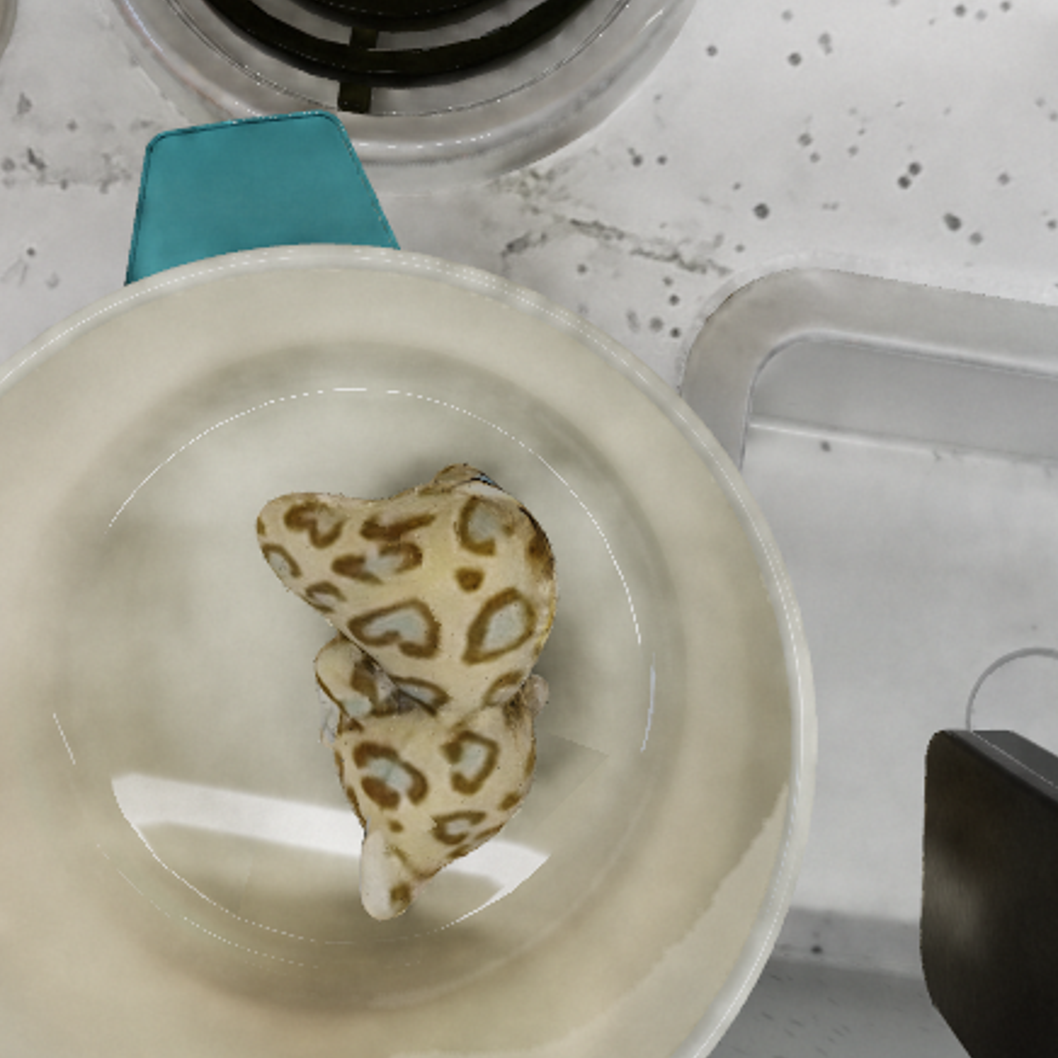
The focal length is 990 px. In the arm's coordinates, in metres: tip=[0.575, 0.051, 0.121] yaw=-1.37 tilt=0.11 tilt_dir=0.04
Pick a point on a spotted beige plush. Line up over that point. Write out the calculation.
Spotted beige plush: at (428, 707)
Spot straight below the gripper: (404, 690)
Gap right in the image ≈ 0.005 m
Gap up in the image ≈ -0.003 m
Image right, in the arm's axes = (cos(yaw), sin(yaw)) = (cos(-1.37), sin(-1.37)) = (0.199, -0.980)
Image up, in the arm's axes = (-sin(yaw), cos(yaw)) = (0.980, 0.199)
Move = gap right · image right + gap up · image up = 0.005 · (0.199, -0.980) + (-0.003) · (0.980, 0.199) = (-0.002, -0.005) m
Goal = tip + move = (0.575, 0.051) + (-0.002, -0.005) = (0.573, 0.046) m
Distance to move = √((-0.002)² + (-0.005)²) = 0.005 m
Lined up to begin with (within 0.02 m)? 0.005 < 0.02, so yes
